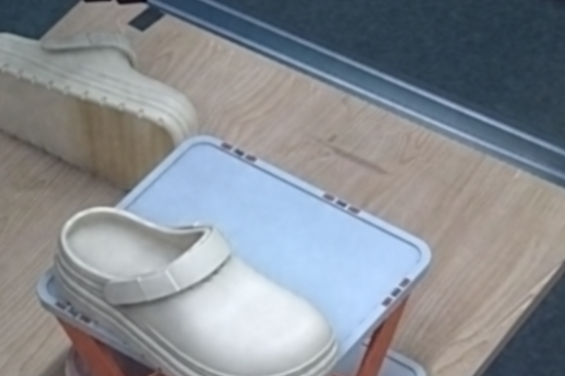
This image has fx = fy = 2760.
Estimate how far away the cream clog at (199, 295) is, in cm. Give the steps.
Actual size ≈ 11.5 cm
Edge pixels: (150, 363), (231, 252)
Size in the image = √((231 − 150)² + (363 − 252)²) = 137 px
Distance = focal length × actual size ÷ size in the image = 2760 × 11.5 ÷ 137 = 231.7 cm
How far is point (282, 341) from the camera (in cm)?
220.1
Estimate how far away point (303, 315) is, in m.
2.215
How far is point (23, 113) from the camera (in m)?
2.666
